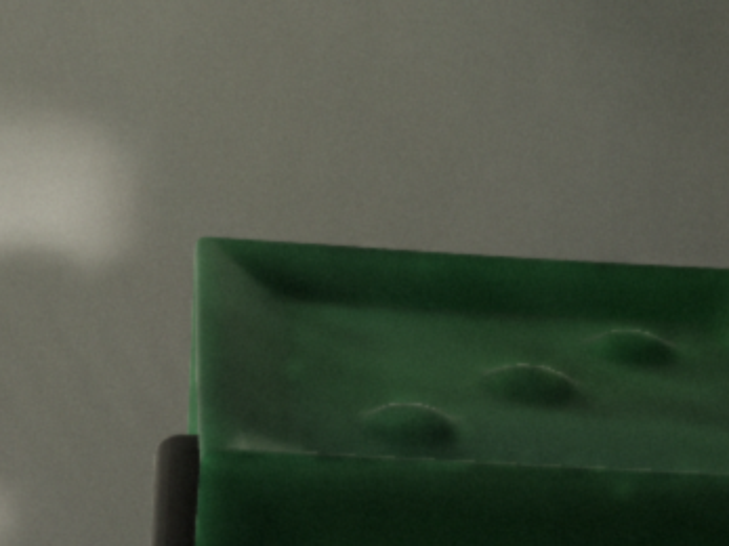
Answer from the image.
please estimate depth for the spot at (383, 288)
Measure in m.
0.18 m.
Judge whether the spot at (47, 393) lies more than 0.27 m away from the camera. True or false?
True.
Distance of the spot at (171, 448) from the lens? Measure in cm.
16 cm.
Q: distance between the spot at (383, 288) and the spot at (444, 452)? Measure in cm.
4 cm.
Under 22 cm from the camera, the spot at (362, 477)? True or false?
True.
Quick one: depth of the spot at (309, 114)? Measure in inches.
13 in.
